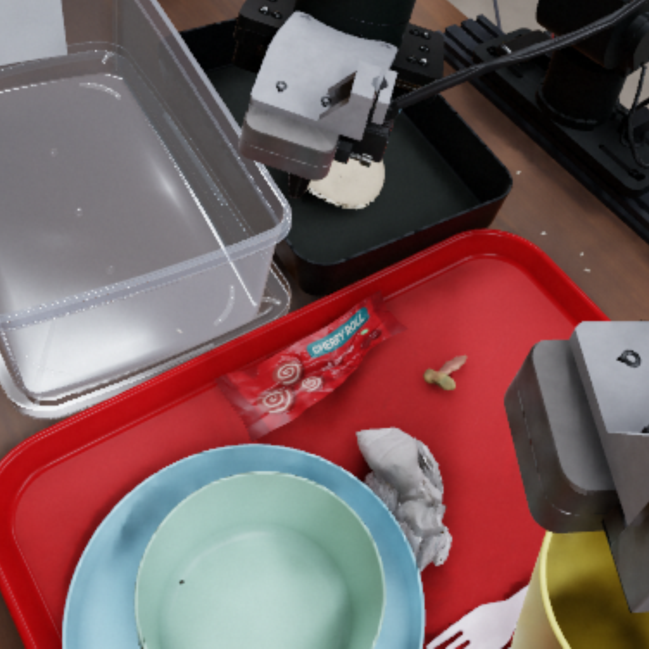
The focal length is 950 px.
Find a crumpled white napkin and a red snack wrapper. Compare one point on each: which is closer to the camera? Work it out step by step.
Crumpled white napkin: at (413, 465), depth: about 55.5 cm
Red snack wrapper: at (328, 368), depth: about 61.2 cm
Comparison: 55.5 < 61.2
Closer: crumpled white napkin
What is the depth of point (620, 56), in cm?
70.4
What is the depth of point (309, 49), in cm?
42.0
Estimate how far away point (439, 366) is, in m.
0.638
